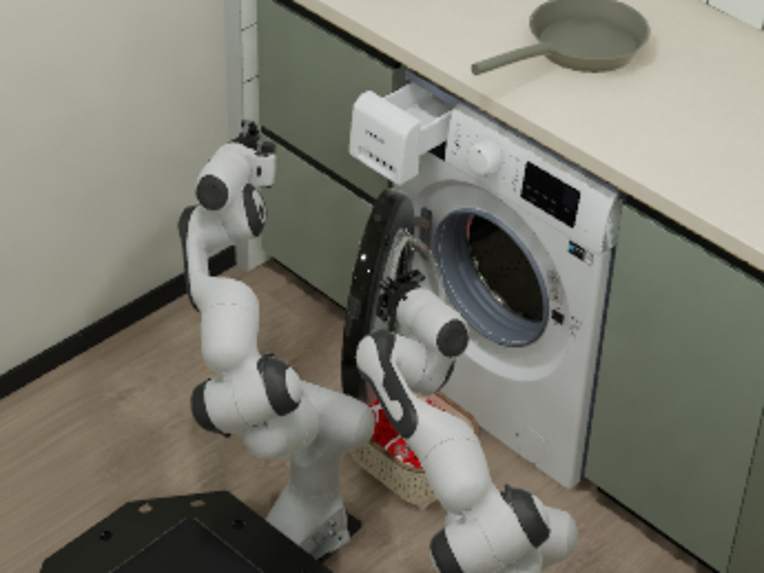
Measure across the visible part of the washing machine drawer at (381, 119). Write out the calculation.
Real size: about 18.5 cm
Opposite edges: (354, 104), (430, 148)
Size in the image = sqrt((430 - 354)^2 + (148 - 104)^2) = 88 px
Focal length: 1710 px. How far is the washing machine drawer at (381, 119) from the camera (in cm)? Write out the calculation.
Distance from the camera = focal length * real size / size in the image = 1710 * 18.5 / 88 = 359.5 cm
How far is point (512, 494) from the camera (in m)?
2.97
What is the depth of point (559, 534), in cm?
325.9
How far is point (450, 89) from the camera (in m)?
3.55
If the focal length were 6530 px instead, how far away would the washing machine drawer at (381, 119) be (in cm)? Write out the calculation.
Distance from the camera = focal length * real size / size in the image = 6530 * 18.5 / 88 = 1372.8 cm
